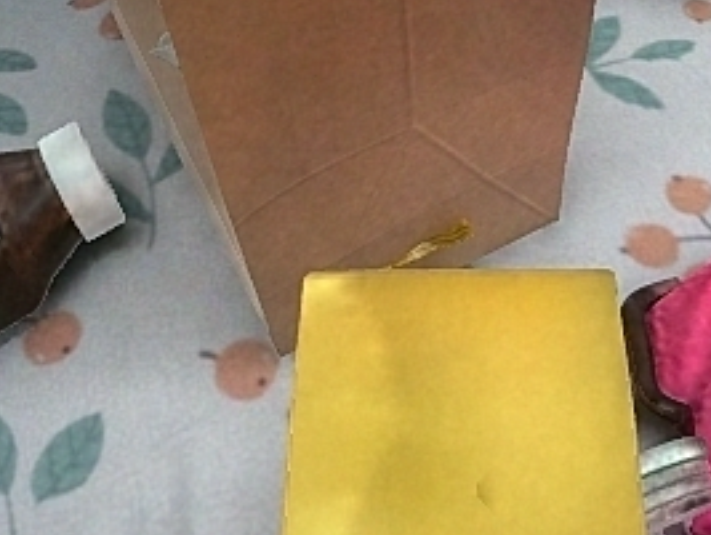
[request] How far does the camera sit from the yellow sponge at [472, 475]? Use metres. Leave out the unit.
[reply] 0.142
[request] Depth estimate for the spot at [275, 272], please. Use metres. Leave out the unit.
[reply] 0.242
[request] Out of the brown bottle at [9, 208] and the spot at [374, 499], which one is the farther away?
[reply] brown bottle at [9, 208]
